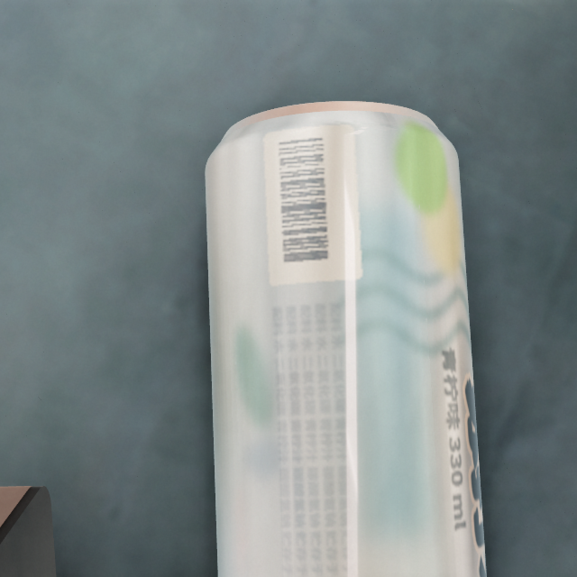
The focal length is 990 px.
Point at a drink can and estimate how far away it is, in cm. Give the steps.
Location: (291, 354)
Edges: (211, 345), (470, 336)
Apparent size = √((470 − 211)² + (345 − 336)²) = 259 px
True size ≈ 5.4 cm
Distance from the camera = focal length × true size ÷ apparent size = 990 × 5.4 ÷ 259 = 20.6 cm
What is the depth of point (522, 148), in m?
0.255
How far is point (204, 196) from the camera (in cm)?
24.9
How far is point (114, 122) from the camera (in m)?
0.250
